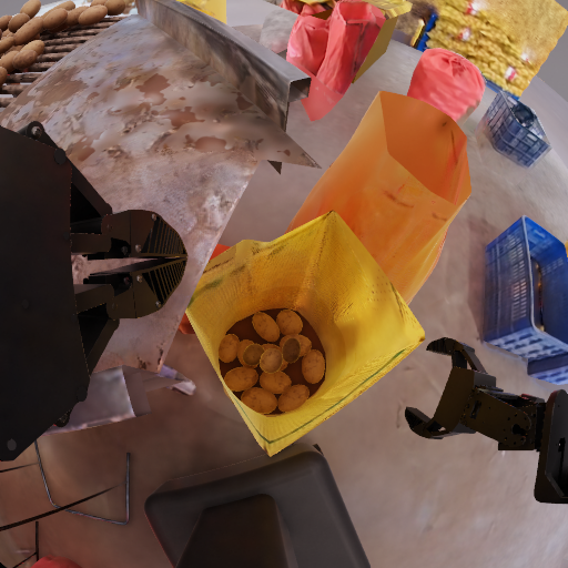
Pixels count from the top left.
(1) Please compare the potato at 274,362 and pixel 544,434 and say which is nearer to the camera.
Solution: pixel 544,434
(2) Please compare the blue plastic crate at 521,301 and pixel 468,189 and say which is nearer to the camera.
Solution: pixel 468,189
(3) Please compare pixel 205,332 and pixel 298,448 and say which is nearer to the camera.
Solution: pixel 205,332
